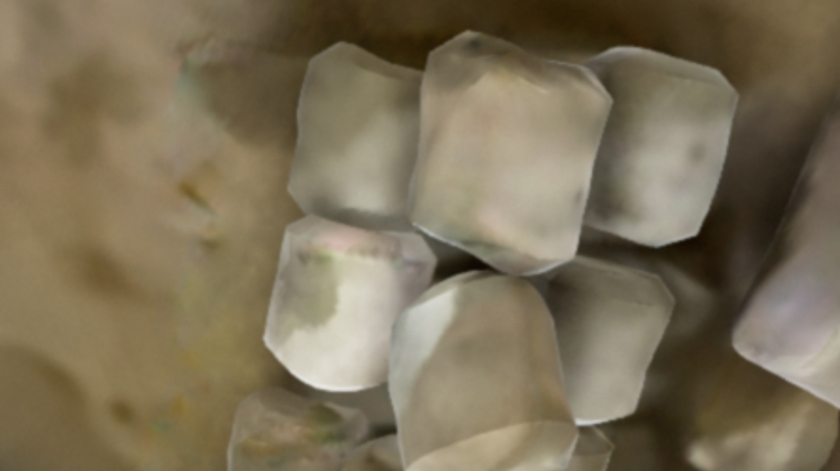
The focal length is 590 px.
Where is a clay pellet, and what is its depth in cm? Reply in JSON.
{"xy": [492, 381], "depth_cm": 12.1}
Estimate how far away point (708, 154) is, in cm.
13.8
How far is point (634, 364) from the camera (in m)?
0.156
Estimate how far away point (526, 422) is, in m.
0.118
